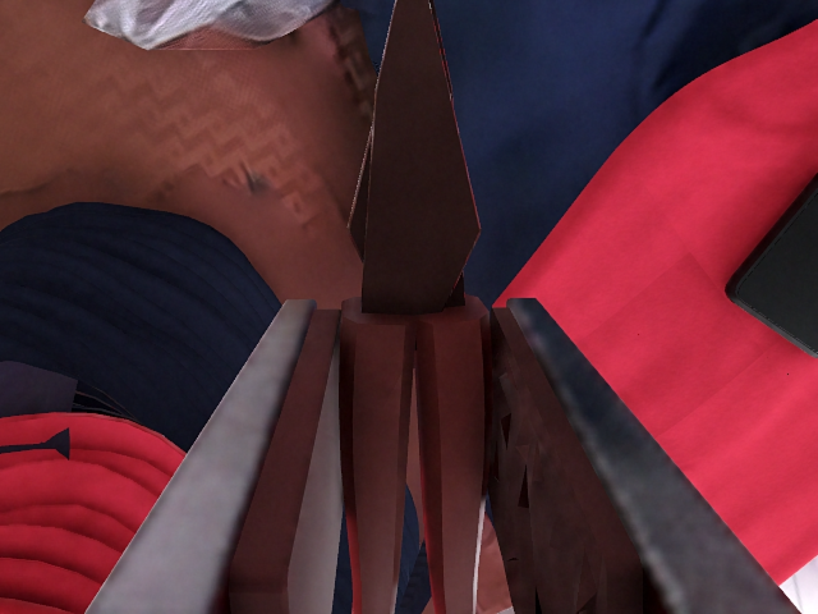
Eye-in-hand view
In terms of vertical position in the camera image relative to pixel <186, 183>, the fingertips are further down.
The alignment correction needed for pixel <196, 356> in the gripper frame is 0.109 meters left and 0.108 meters down.
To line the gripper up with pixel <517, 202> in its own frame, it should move 0.065 meters right and 0.027 meters down.
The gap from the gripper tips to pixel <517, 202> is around 0.285 meters.
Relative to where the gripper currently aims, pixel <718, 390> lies 0.167 meters right and 0.118 meters down.
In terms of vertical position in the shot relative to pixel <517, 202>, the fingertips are further down.
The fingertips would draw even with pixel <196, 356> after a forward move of 0.261 meters.
